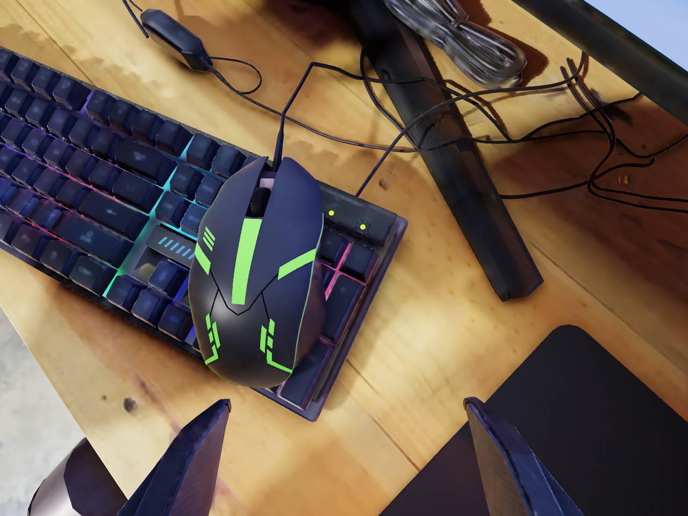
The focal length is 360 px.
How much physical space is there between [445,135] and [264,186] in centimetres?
12.6

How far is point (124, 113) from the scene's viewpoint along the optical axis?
0.752ft

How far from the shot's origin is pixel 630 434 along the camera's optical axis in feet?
0.636

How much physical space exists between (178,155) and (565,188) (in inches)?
9.82

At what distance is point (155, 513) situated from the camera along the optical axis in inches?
3.17

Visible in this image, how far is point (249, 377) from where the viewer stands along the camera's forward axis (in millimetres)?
173

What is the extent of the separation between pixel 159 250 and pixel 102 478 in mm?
190

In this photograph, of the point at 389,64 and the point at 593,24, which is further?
the point at 389,64

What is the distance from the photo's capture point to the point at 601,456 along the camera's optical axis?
0.192 metres

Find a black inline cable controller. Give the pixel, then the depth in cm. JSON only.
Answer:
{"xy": [150, 21], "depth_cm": 26.6}

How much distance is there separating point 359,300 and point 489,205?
0.103 meters

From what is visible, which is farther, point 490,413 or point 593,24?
point 593,24

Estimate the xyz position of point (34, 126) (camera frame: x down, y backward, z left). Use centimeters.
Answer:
(-9.0, -24.4, 21.2)

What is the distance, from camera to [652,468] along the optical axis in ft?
0.621

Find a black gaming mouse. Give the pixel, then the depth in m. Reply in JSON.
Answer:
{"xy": [276, 241], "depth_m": 0.166}

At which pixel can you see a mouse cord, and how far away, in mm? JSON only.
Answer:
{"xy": [280, 140], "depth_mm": 202}

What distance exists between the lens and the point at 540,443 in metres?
0.196

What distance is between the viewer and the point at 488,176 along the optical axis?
0.771 ft

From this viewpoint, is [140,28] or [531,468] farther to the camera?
[140,28]

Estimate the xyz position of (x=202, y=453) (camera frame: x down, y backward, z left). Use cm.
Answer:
(5.5, -10.1, 4.0)
